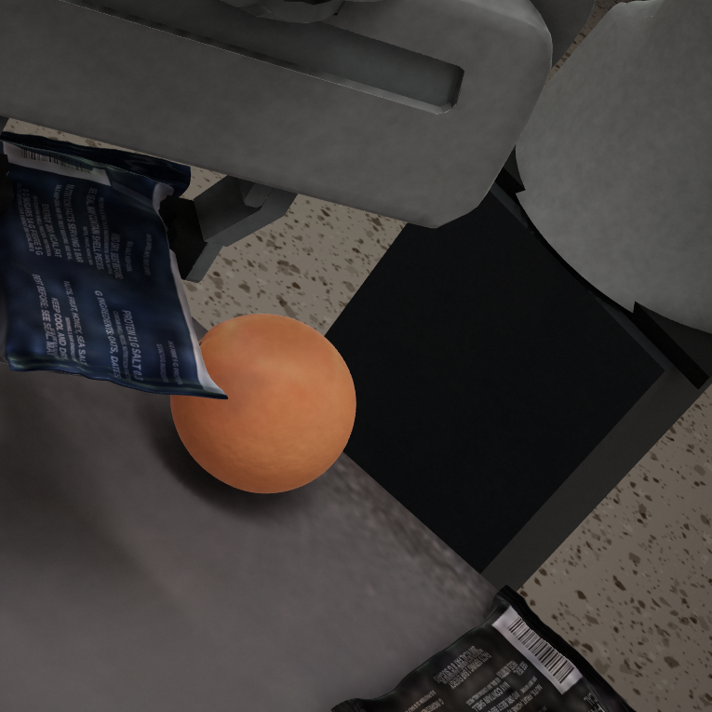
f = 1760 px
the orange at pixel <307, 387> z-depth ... 543 mm.
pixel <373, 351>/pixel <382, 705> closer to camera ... Pixel <382, 705>.
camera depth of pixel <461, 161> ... 488 mm.
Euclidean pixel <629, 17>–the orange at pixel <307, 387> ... 343 mm.
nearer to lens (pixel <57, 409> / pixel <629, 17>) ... Pixel <57, 409>.
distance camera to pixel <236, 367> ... 541 mm.
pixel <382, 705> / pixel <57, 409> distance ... 138 mm.
